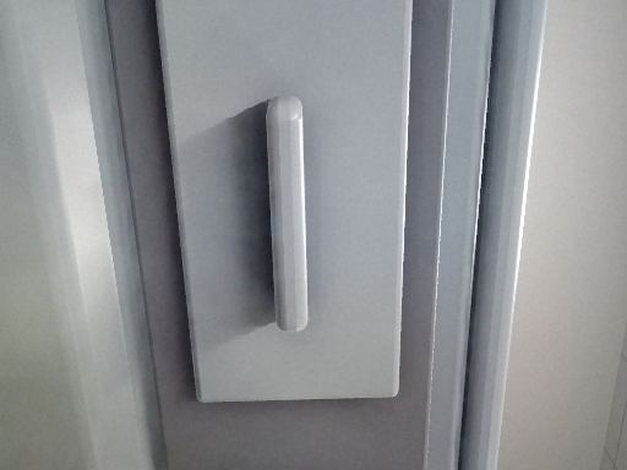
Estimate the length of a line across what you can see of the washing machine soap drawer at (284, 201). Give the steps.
Actual size ~ 4.9 cm
Endpoints: (176, 201), (405, 201)
Size in the image = 405 - 176 = 229 px
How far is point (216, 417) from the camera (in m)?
0.173
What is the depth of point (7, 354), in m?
0.147
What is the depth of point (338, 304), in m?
0.156
